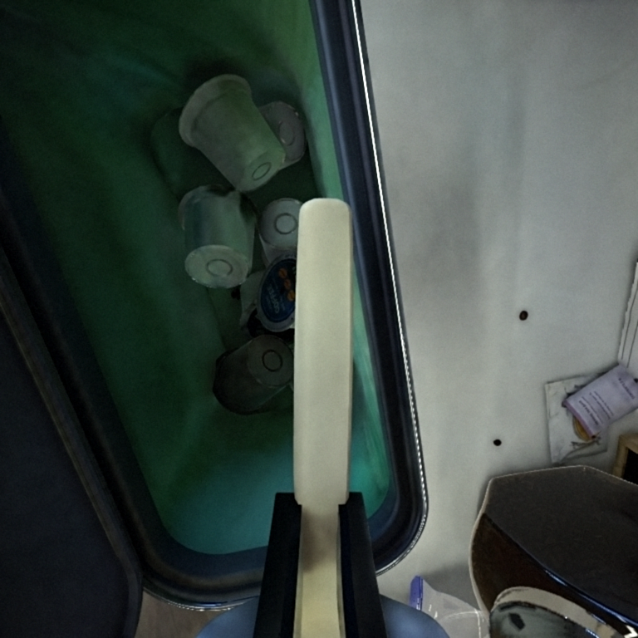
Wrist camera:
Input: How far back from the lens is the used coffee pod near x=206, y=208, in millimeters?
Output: about 185 millimeters
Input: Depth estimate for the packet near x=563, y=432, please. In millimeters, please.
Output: about 370 millimeters
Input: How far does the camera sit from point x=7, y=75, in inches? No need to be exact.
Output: about 4 inches
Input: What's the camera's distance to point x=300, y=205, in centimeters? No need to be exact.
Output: about 21 centimeters
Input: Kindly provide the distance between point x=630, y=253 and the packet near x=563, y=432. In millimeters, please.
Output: about 203 millimeters
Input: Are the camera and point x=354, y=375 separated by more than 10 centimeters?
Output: yes
